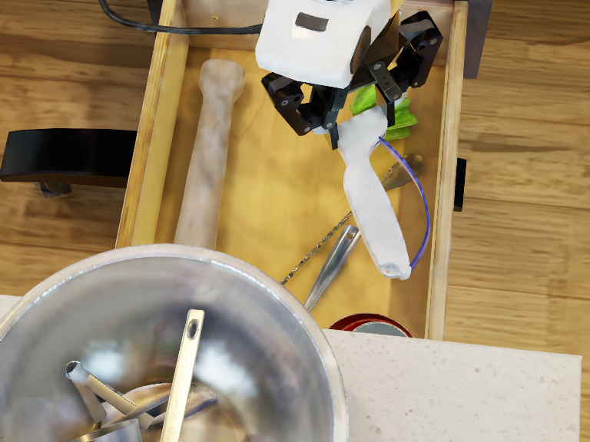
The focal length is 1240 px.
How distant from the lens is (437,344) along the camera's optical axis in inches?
28.35

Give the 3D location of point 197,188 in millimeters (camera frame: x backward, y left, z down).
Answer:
(-1068, 84, -28)

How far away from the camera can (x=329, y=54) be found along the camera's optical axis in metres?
0.79

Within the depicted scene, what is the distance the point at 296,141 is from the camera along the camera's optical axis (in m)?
1.13

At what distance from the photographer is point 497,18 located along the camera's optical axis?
1.89 m

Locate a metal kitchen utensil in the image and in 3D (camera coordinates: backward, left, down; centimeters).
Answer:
(114, 406), at (-69.7, 10.1, 10.4)

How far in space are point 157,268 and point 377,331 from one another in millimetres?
368

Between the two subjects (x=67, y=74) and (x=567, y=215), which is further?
(x=67, y=74)

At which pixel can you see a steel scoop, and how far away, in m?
[191,348], 0.684 m

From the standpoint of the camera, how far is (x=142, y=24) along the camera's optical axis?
2.851 ft

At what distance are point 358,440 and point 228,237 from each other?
1.370 ft

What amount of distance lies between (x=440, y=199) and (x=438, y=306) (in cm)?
9.2

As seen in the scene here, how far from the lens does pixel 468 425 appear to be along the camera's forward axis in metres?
0.70

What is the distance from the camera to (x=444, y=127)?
1031 millimetres

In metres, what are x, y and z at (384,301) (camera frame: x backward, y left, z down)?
(-1.061, -0.076, 0.069)

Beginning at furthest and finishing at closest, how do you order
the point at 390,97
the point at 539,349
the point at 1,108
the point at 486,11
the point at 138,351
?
the point at 1,108 > the point at 539,349 > the point at 486,11 > the point at 390,97 > the point at 138,351

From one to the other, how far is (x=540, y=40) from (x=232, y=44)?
0.84 metres

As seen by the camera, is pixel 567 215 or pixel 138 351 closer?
pixel 138 351

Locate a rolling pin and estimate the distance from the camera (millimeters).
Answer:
(220, 74), 1112 millimeters

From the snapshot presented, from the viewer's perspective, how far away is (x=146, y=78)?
73.50 inches
